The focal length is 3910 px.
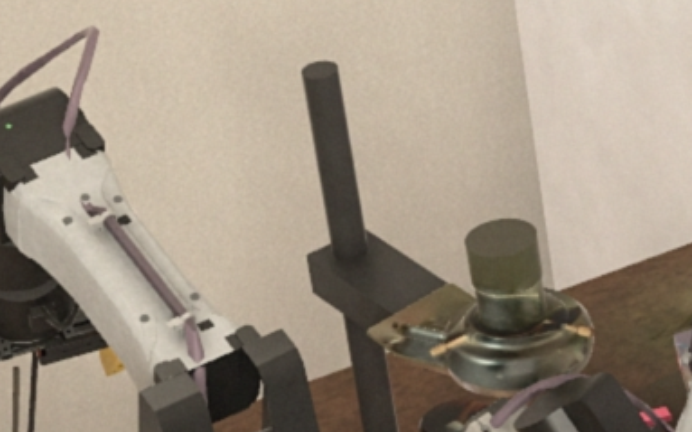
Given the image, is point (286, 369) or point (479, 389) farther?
point (479, 389)

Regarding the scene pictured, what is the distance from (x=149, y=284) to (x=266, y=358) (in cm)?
8.5

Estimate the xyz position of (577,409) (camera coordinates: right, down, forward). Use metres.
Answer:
(0.147, 0.123, 2.485)

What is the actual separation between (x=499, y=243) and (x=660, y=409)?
0.951 feet

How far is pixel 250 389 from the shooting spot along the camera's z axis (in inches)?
85.22

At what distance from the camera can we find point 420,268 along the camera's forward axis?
9.008 feet

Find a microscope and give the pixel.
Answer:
[441, 335]

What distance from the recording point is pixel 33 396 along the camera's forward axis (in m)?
2.429

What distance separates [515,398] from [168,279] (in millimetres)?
457

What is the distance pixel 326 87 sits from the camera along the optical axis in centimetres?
269.8

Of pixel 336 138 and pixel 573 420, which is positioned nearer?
pixel 573 420

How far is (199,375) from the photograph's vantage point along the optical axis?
83.60 inches

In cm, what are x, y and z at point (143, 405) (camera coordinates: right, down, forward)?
(-10.9, 10.2, 210.8)

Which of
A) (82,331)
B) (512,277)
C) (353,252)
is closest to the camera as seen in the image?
(82,331)

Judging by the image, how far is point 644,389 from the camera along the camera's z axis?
2.874 metres

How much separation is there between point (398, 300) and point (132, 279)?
569mm

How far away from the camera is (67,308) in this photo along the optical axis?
238.4 centimetres

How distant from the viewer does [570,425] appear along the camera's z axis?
249.3 cm
